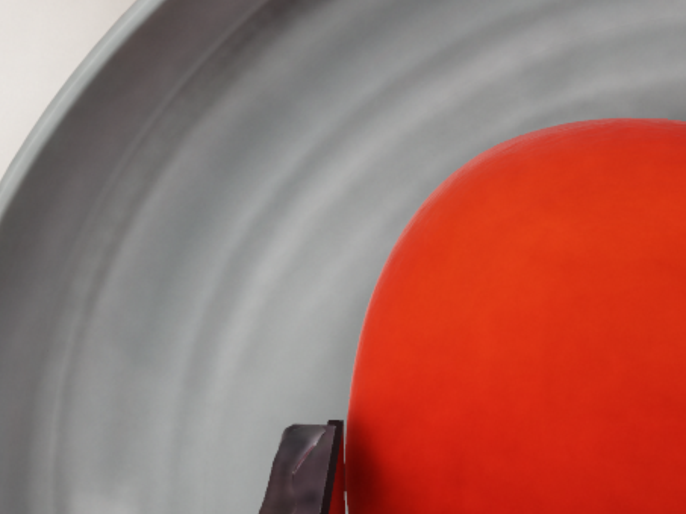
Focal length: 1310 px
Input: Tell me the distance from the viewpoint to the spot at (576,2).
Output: around 19.3 cm
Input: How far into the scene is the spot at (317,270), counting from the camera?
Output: around 20.8 cm
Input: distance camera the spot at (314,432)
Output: around 15.2 cm
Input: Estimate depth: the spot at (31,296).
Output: around 19.5 cm
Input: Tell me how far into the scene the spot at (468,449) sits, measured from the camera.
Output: around 14.4 cm
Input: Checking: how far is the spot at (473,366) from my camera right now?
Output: around 14.7 cm
